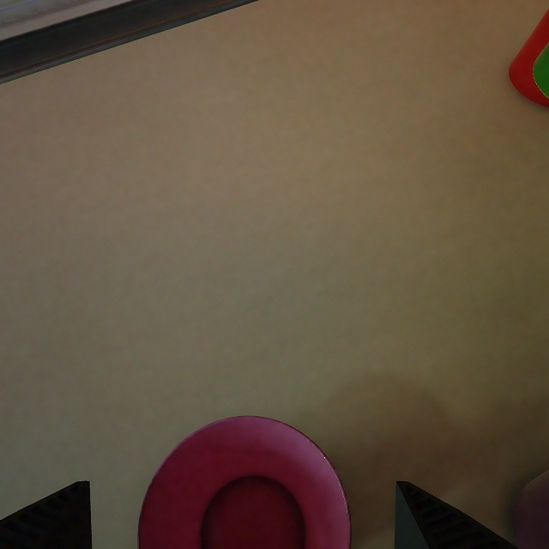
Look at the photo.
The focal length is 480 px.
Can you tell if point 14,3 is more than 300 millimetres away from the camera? yes
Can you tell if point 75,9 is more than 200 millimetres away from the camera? yes
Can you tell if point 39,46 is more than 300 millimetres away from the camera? yes
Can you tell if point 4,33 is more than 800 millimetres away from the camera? no
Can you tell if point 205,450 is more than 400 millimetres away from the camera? no
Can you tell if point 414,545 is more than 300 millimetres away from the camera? no
